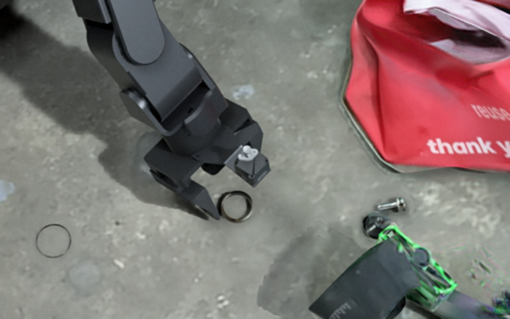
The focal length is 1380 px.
Please work out how wide the metal ring at column 240, row 192 is. (Unit: meters) Leave out the unit. 0.03
